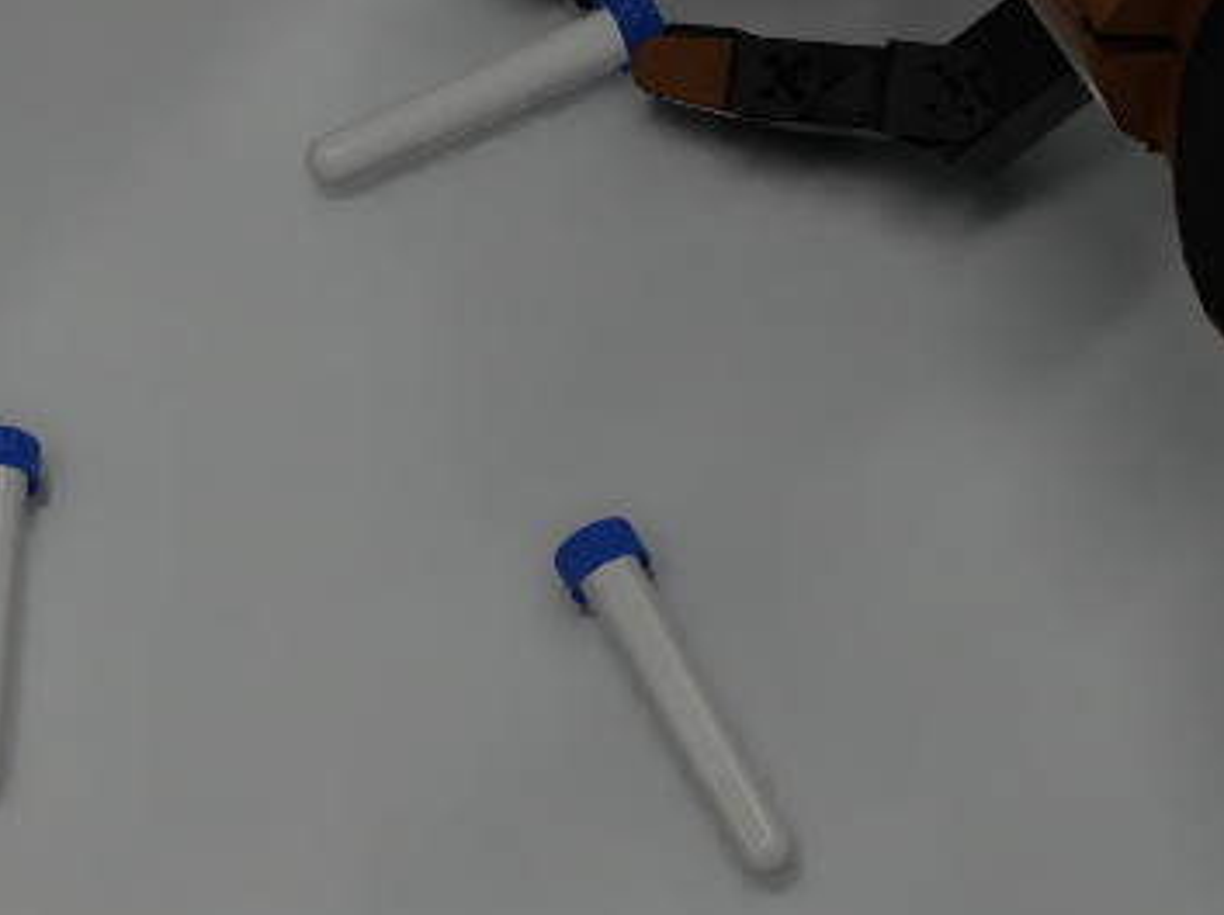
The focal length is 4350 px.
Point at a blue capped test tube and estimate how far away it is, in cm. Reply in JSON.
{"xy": [331, 154], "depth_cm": 114.1}
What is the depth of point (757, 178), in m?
1.140
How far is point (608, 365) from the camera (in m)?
1.119
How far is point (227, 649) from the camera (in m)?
1.095
